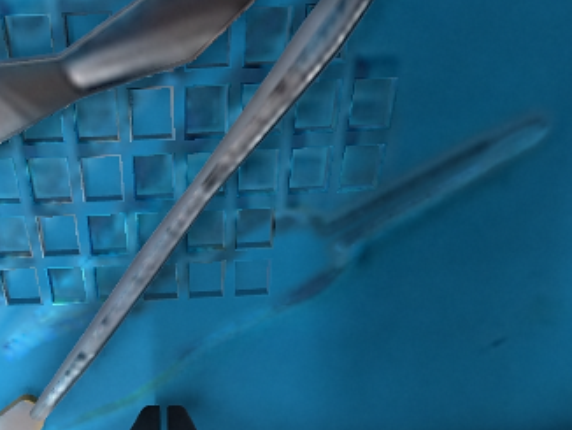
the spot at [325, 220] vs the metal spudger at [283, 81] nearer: The metal spudger at [283, 81]
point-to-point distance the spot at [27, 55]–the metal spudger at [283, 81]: 36 mm
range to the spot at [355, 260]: 102 mm
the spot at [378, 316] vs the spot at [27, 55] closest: The spot at [27, 55]
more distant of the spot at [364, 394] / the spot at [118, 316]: The spot at [364, 394]
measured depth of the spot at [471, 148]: 98 mm
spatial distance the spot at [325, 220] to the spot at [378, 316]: 24 mm
